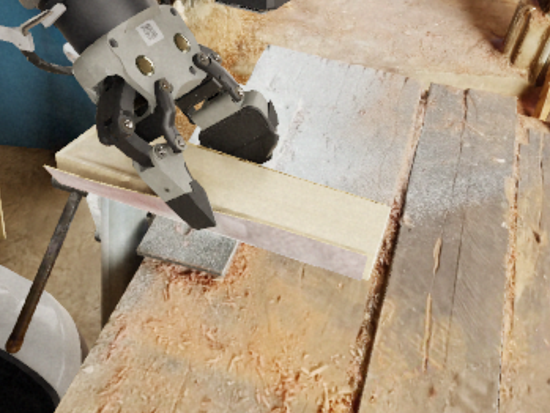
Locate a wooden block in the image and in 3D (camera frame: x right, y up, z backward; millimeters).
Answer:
(273, 197), at (-1, 6, -349)

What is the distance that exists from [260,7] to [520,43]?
5.898 feet

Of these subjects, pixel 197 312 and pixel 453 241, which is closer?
pixel 197 312

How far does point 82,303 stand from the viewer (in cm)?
136.0

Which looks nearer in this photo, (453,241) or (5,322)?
(453,241)

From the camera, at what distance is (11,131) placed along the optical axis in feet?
5.307

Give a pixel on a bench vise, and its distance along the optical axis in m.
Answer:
(26, 317), 0.744 m

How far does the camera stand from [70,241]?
4.833ft

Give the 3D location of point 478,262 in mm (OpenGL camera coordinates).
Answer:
(214, -58, -586)

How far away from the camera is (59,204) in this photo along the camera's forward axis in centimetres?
154.8

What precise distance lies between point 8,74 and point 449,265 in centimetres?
129.4

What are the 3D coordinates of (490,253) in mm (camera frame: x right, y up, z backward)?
(230, -49, -594)

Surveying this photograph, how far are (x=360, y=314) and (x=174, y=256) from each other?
19.6cm

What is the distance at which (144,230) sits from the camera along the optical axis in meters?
0.624

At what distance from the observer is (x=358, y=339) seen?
0.533 m

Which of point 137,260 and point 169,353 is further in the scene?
point 137,260

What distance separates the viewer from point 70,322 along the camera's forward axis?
1.017 m

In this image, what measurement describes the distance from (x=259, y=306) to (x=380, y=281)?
13.0 cm

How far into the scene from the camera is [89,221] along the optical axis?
151.8 centimetres
